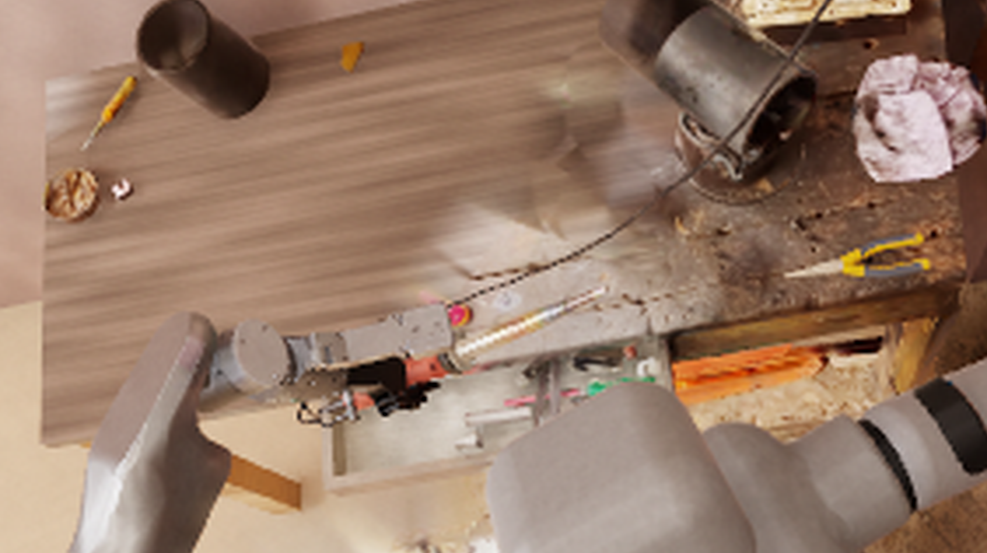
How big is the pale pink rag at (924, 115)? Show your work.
Actual span ≈ 15.4 cm
Edges: (854, 121), (986, 110)
Span in the image = √((986 - 854)² + (121 - 110)²) = 132 px
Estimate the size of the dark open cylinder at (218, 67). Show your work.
Actual span ≈ 18.0 cm
Edges: (144, 15), (262, 97)
Span in the image = √((262 - 144)² + (97 - 15)²) = 144 px
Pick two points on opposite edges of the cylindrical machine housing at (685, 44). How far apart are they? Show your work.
Actual span ≈ 10.9 cm
Edges: (654, 86), (717, 2)
Span in the image = √((717 - 654)² + (86 - 2)²) = 105 px
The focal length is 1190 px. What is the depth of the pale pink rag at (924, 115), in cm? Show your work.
Distance from the camera = focal length × actual span / span in the image = 1190 × 15.4 / 132 = 138.8 cm
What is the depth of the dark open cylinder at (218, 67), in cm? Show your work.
Distance from the camera = focal length × actual span / span in the image = 1190 × 18.0 / 144 = 148.8 cm
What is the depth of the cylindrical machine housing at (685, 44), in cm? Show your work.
Distance from the camera = focal length × actual span / span in the image = 1190 × 10.9 / 105 = 123.5 cm
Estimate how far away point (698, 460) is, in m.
0.711
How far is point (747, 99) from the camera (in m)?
1.208
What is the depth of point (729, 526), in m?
0.710
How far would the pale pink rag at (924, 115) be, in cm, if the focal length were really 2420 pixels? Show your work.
Distance from the camera = focal length × actual span / span in the image = 2420 × 15.4 / 132 = 282.3 cm
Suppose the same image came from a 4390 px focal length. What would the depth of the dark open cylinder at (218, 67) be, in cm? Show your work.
Distance from the camera = focal length × actual span / span in the image = 4390 × 18.0 / 144 = 548.8 cm
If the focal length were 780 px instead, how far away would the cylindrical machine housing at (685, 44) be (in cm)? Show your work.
Distance from the camera = focal length × actual span / span in the image = 780 × 10.9 / 105 = 81.0 cm
